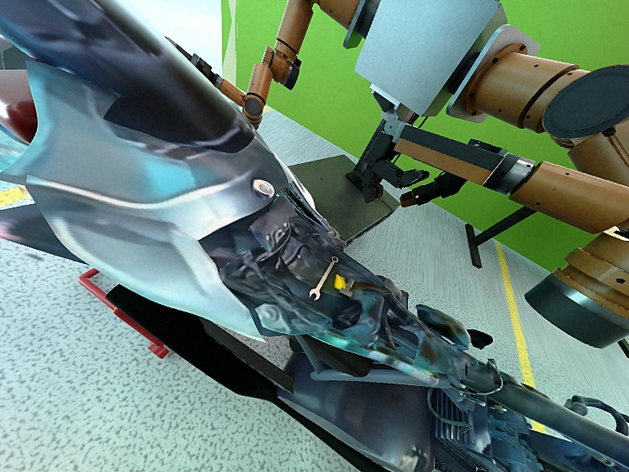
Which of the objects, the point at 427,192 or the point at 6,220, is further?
the point at 427,192

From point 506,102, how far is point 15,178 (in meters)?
0.860

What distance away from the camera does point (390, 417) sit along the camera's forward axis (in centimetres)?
46.6

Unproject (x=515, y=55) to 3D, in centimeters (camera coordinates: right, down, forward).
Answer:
(51.4, -46.2, 50.1)

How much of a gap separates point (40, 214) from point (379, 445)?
0.714 m

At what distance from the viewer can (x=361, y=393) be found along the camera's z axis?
47.9 cm

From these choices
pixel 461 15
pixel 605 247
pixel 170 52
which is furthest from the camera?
pixel 461 15

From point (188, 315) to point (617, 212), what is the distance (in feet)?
2.511

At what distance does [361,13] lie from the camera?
672mm

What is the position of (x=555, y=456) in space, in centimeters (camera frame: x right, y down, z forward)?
(51.1, 46.8, 41.5)

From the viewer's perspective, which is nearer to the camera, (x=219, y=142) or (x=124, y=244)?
(x=124, y=244)

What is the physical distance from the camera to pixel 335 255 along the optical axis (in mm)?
422

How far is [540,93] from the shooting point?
1.489 ft

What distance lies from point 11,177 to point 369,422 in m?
0.671

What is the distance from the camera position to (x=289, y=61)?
888 mm

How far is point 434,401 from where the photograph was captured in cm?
49.5

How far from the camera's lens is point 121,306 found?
0.475 m
